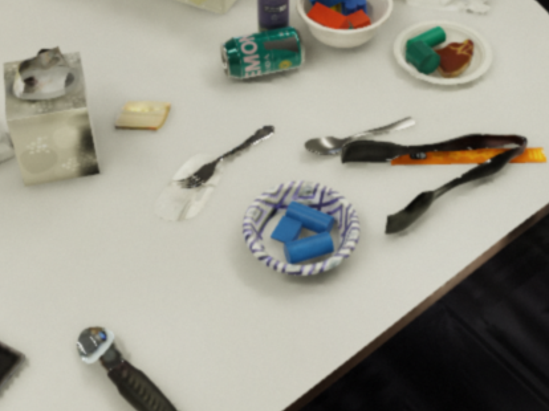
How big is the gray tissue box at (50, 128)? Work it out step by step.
Real size ≈ 18.1 cm
Endpoints: (37, 53), (59, 180)
Size in the image = √((59 - 37)² + (180 - 53)²) = 129 px
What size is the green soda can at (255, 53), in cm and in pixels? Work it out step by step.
Real size ≈ 13.3 cm
Endpoints: (221, 60), (303, 45)
Size in the image = √((303 - 221)² + (60 - 45)²) = 83 px
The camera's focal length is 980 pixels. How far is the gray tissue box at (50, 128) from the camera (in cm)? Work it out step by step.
Depth = focal length × real size / size in the image = 980 × 18.1 / 129 = 137.5 cm
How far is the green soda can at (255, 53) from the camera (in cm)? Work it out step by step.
Depth = focal length × real size / size in the image = 980 × 13.3 / 83 = 157.0 cm
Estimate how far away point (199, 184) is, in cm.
136.1
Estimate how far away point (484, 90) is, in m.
1.50
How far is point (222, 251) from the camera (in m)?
1.29
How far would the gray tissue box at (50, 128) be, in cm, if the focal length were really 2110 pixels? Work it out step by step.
Depth = focal length × real size / size in the image = 2110 × 18.1 / 129 = 296.1 cm
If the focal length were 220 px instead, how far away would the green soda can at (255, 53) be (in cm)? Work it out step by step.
Depth = focal length × real size / size in the image = 220 × 13.3 / 83 = 35.3 cm
